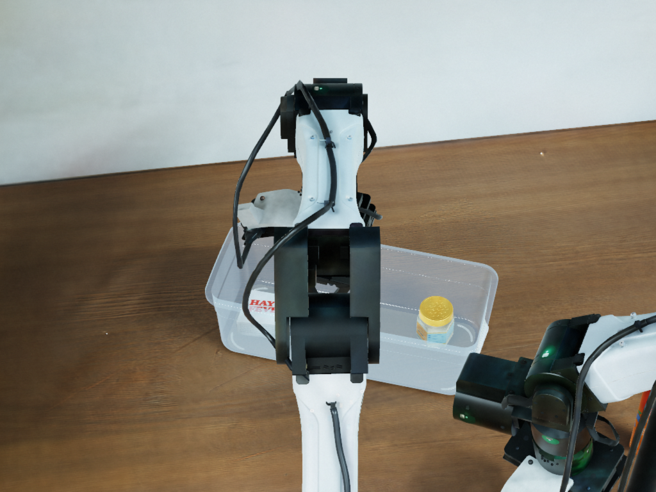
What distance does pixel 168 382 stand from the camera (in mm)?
1604

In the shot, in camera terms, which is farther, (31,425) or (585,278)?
(585,278)

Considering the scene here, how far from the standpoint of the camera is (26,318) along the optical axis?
1.67 meters

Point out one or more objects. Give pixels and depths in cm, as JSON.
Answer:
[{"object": "black cable", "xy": [631, 456], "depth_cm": 101.2}]

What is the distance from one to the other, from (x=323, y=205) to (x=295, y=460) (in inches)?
16.60

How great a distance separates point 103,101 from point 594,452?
770 millimetres

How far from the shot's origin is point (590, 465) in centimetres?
135.6

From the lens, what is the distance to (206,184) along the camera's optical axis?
5.982ft

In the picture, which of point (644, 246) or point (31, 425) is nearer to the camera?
point (31, 425)

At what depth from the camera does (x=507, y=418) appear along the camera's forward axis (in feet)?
4.22

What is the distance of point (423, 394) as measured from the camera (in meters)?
1.59

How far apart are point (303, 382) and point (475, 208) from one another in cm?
65.0

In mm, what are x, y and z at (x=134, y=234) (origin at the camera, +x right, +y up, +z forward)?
(-245, 15, 1764)

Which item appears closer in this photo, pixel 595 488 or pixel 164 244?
pixel 595 488

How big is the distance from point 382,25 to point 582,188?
0.34m

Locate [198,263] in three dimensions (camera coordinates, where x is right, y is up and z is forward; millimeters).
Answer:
(-160, -22, 1729)

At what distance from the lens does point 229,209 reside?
70.55 inches

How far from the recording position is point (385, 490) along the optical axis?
1.50 meters
